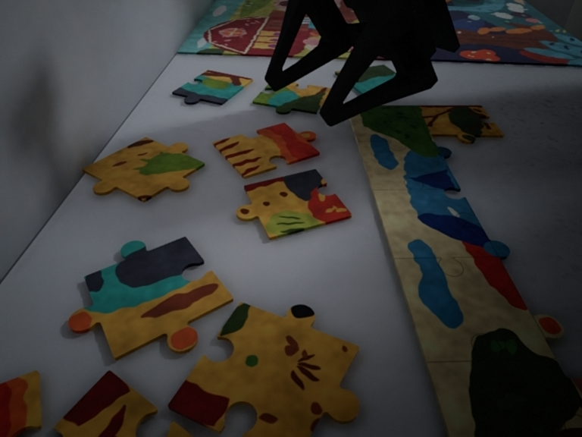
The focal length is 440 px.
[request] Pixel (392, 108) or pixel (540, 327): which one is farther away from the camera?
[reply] pixel (392, 108)
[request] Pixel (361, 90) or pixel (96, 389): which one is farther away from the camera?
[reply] pixel (361, 90)
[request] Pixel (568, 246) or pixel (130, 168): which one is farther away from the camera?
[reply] pixel (130, 168)
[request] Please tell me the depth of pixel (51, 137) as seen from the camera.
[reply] 25.6 centimeters
